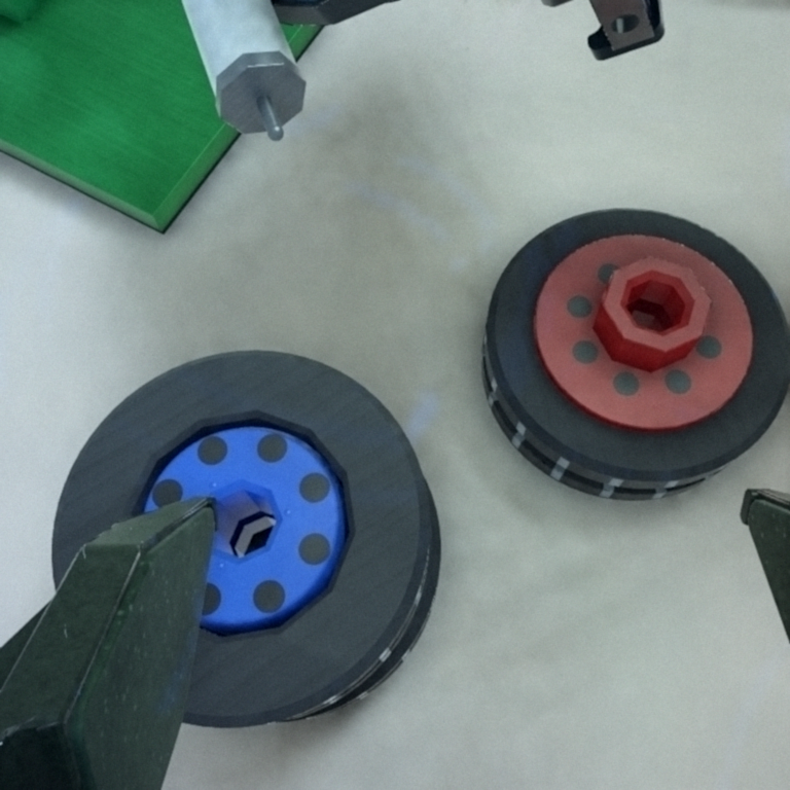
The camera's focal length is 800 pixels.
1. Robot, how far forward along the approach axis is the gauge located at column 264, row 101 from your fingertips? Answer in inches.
About 2.4in.
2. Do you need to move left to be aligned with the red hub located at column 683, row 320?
No.
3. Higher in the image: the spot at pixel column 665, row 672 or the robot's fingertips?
The robot's fingertips.
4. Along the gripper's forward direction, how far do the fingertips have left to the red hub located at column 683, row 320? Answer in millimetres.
About 60mm.
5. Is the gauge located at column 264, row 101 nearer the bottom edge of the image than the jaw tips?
No.
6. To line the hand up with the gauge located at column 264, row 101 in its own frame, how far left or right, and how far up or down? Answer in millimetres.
38mm left, 52mm up.
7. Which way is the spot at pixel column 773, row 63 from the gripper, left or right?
Right.
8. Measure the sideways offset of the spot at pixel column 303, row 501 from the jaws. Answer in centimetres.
3.0cm left.
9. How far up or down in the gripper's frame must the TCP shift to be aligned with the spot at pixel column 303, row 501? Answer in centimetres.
1.5cm down.
